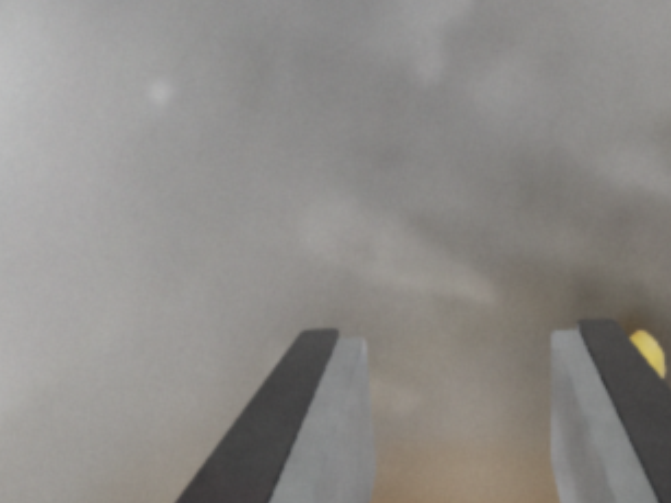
In this image, is point (604, 248) over 25cm away from the camera? Answer: No.
In this image, is point (669, 195) over 20cm away from the camera? Answer: No.
In this image, is point (239, 230) over 6cm away from the camera? Answer: Yes.
In this image, is point (337, 5) over 20cm away from the camera? Answer: No.
In this image, is point (589, 445) over 3.5cm away from the camera? Answer: Yes.
In this image, is point (331, 340) over 4.3cm away from the camera? Answer: Yes.
how far away is point (554, 97) from the camera in this shot
Measure in cm. A rough figure will do. Answer: That's 11cm.
Could you work out the distance between point (337, 5) and point (239, 230) (cm)? A rough figure will do. Answer: Around 4cm.
